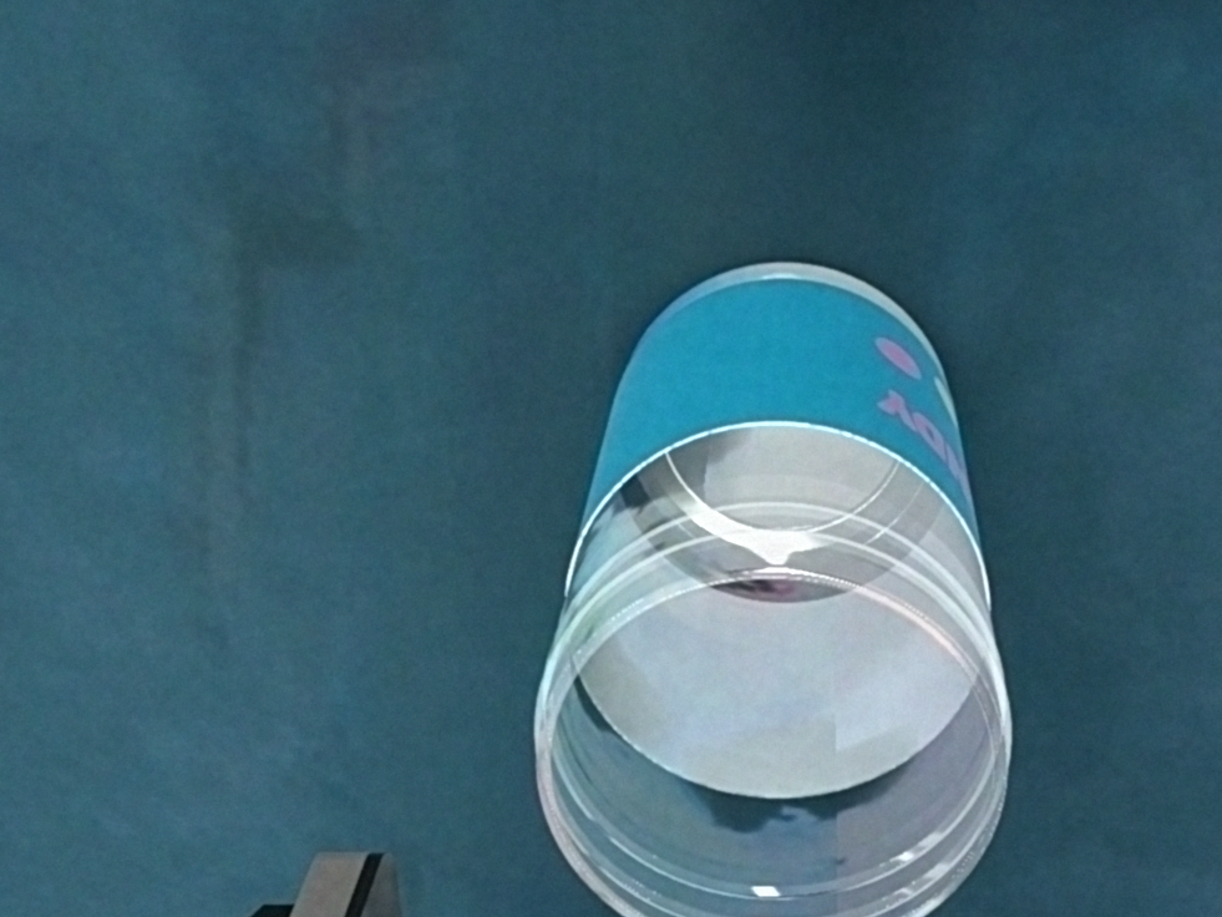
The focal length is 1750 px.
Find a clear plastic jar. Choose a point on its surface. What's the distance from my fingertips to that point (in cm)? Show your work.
Where the fingertips would meet: at (818, 889), depth ≈ 18.5 cm
Clear plastic jar: at (685, 678), depth ≈ 26.0 cm
Ahead = object depth - fingertip depth = 26.0 - 18.5 = 7.5 cm
Right of the fingertips ≈ -1.9 cm
Down from the fingertips ≈ -2.4 cm
Distance = √(ahead² + right² + down²) = √(7.5² + (-1.9)² + (-2.4)²) = 8.1 cm
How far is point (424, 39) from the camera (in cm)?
25.7
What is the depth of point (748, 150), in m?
0.265
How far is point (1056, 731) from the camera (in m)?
0.318
